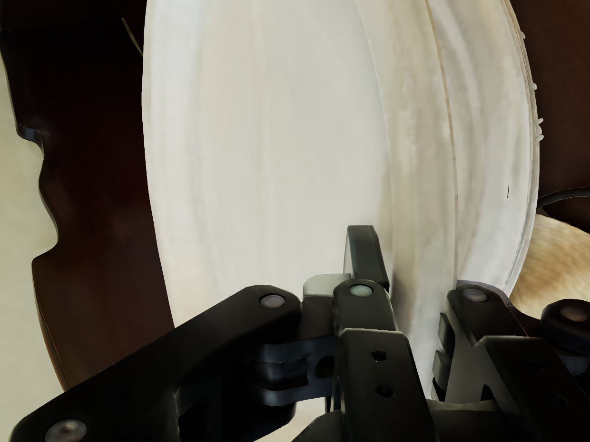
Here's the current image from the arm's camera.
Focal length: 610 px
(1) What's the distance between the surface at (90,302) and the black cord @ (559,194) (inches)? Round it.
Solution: My estimate is 12 inches.
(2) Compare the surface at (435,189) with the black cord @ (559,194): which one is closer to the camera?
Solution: The surface at (435,189) is closer to the camera.
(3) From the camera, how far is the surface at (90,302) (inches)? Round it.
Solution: Somewhere near 16 inches.
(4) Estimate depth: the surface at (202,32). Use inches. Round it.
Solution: About 11 inches from the camera.
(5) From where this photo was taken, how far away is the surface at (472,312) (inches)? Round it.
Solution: 5 inches from the camera.
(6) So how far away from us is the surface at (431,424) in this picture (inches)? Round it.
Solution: Close to 3 inches.
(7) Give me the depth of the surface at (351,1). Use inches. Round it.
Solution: 7 inches from the camera.
